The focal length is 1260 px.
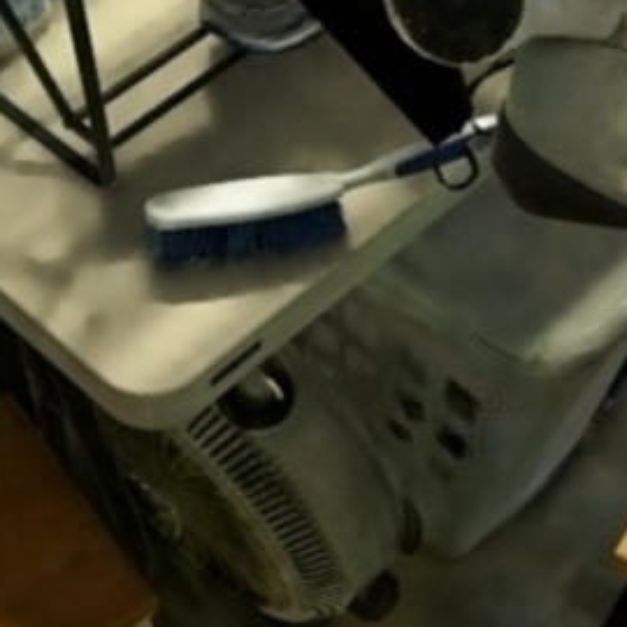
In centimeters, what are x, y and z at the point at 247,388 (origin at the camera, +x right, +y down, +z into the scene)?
(-6.9, 8.1, 135.1)

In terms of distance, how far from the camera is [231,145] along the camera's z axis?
113.3 centimetres

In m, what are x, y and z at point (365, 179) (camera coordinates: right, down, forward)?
(0.043, -0.105, 1.025)

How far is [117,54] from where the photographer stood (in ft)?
3.925

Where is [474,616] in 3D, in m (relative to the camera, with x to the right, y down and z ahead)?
(0.232, 0.437, 1.777)

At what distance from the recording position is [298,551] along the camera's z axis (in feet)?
4.525

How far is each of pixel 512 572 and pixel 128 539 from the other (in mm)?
564

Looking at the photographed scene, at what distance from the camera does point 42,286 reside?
1041 millimetres

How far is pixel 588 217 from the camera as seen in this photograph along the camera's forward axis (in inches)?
28.81

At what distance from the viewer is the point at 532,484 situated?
1801 mm

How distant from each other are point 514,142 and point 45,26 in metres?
0.605

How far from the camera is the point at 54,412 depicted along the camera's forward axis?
1.540 m

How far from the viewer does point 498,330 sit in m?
1.336

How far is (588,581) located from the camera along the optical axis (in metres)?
1.809

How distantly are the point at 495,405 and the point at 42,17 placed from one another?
0.616 m
